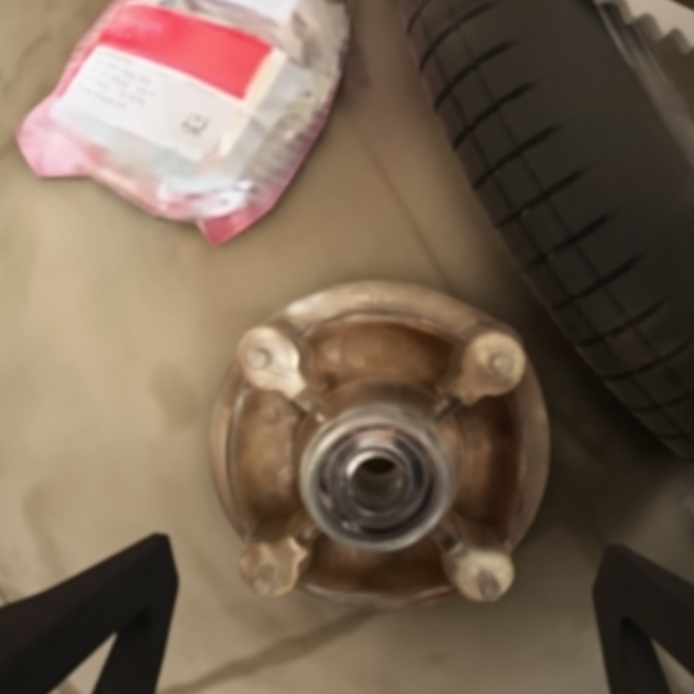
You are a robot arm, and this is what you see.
How far back from the lens is the motorcycle wheel @ (573, 172)? Answer in a sentence.
Answer: I'd estimate 15.3 cm.
Depth reading at the spot at (136, 637)? Tell me briefly.
Answer: Approximately 8.9 cm.
Depth reading at the spot at (619, 648)? Tell me briefly.
Answer: Close to 8.4 cm.
Of the spot at (186, 116) and the spot at (655, 295), which one is farther from the camera? Answer in a sentence.
Answer: The spot at (186, 116) lies farther out.
